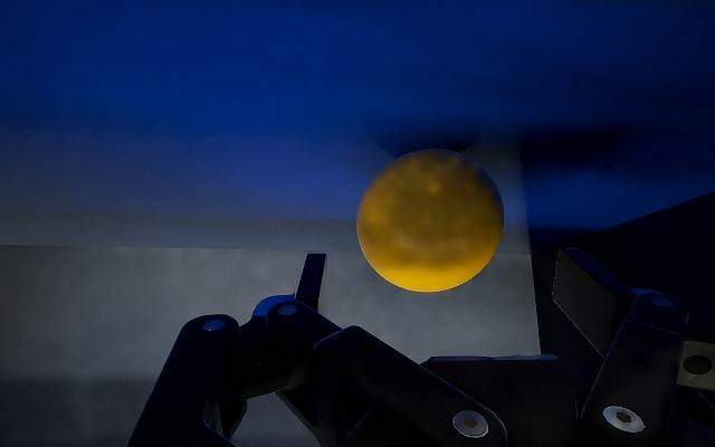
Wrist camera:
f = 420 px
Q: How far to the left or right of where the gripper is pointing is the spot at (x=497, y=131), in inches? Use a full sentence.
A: The left-right offset of the spot at (x=497, y=131) with respect to the end effector is 0.9 inches right.
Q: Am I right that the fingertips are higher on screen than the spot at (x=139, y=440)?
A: Yes.
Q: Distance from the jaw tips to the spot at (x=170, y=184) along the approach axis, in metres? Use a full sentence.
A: To be level with the spot at (x=170, y=184), the gripper must still advance 0.065 metres.
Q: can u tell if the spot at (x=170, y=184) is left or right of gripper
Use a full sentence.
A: Horizontally, the spot at (x=170, y=184) is offset from the gripper to the left.
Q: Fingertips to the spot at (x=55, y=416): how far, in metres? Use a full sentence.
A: The Euclidean distance from the gripper fingertips to the spot at (x=55, y=416) is 0.373 metres.
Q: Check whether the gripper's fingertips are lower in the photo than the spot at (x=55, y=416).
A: No.
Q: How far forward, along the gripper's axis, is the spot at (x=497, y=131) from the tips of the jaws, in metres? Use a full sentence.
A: Measured along the approach axis, the fingertips are short of the spot at (x=497, y=131) by 0.011 metres.
